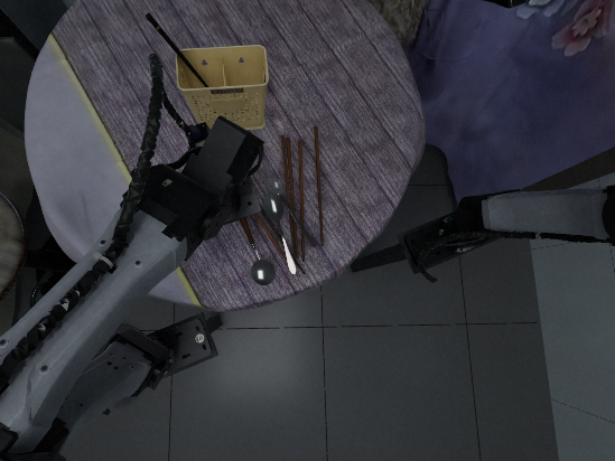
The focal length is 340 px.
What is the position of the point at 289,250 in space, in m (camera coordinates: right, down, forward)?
(-0.039, 0.038, 0.662)

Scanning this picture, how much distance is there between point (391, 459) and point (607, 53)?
1.44 m

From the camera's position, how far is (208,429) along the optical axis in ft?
4.21

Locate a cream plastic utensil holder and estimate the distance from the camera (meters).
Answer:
[235, 80], 0.642 meters

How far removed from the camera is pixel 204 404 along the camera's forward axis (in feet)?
4.25

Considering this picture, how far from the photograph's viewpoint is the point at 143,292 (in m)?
0.28

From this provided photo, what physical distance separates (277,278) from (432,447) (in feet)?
3.85

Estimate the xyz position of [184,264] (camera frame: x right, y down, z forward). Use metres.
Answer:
(-0.240, 0.066, 0.641)

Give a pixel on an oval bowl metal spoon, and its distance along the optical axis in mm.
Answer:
(273, 209), 681 mm

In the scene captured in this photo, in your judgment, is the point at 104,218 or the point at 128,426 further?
the point at 128,426

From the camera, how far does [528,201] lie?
48.8 centimetres

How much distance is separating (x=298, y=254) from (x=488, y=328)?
3.871 feet

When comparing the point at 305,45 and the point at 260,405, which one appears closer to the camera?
the point at 305,45

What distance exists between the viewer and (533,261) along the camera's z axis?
1567 mm

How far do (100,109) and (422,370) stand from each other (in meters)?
1.42

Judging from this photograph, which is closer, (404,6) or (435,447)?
(404,6)

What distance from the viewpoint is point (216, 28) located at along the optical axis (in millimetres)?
741

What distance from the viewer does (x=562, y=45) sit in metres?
0.97

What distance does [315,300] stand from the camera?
4.670 ft
